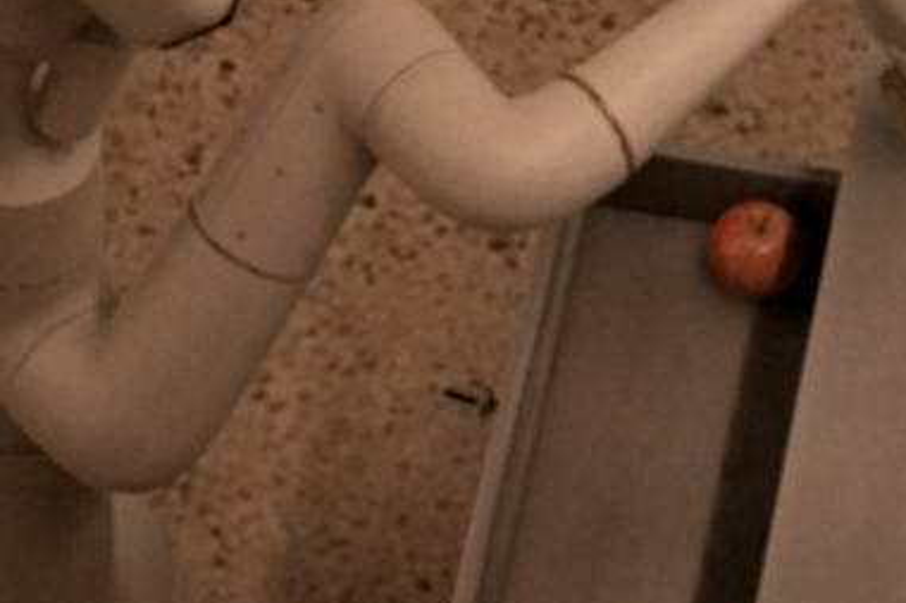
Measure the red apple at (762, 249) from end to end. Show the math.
Physical size ≈ 8.0 cm
Endpoints: (710, 249), (805, 249)
Size in the image = 805 - 710 = 95 px
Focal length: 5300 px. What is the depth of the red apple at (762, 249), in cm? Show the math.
Distance = focal length * physical size / size in the image = 5300 * 8.0 / 95 = 446.3 cm
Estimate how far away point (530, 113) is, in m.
3.93
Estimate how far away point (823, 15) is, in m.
5.45
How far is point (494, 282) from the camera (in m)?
5.21
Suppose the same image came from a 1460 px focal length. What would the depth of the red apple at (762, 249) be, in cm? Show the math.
Distance = focal length * physical size / size in the image = 1460 * 8.0 / 95 = 122.9 cm
